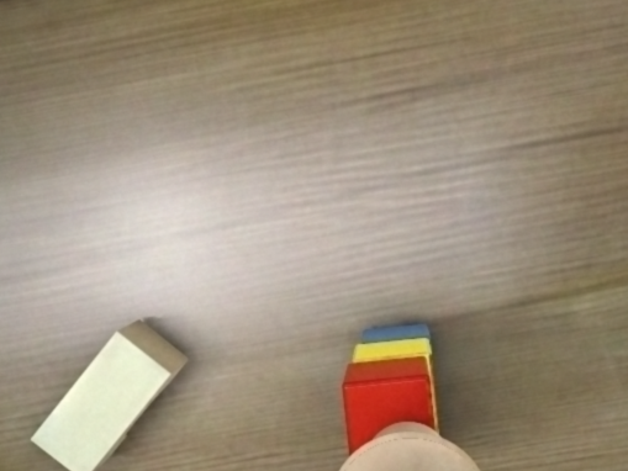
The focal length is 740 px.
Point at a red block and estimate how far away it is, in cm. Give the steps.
Location: (401, 400)
Opposite edges: (344, 410), (432, 400)
Size in the image = √((432 − 344)² + (410 − 400)²) = 89 px
Actual size ≈ 3.0 cm
Depth = focal length × actual size / size in the image = 740 × 3.0 / 89 = 24.9 cm
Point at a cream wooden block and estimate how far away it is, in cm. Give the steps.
Location: (127, 385)
Opposite edges: (59, 461), (160, 335)
Size in the image = √((160 − 59)² + (461 − 335)²) = 161 px
Actual size ≈ 6.7 cm
Depth = focal length × actual size / size in the image = 740 × 6.7 / 161 = 30.8 cm
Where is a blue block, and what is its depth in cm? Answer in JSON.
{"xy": [420, 332], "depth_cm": 32.0}
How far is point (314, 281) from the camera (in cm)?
33.7
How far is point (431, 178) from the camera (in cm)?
33.2
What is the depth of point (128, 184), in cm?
33.4
